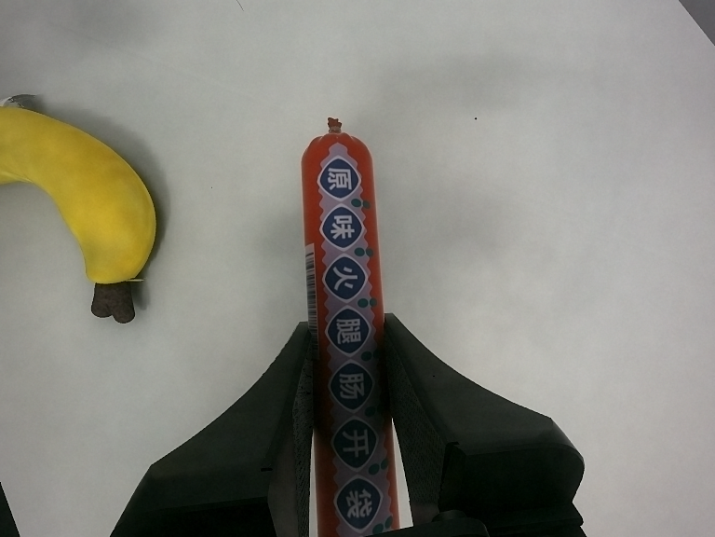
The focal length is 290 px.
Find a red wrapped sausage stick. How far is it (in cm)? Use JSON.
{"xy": [345, 219], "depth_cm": 9.8}
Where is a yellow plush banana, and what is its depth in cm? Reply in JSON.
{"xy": [85, 204], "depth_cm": 16.8}
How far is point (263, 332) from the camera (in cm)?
19.9
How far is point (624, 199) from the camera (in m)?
0.195
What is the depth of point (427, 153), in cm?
20.5
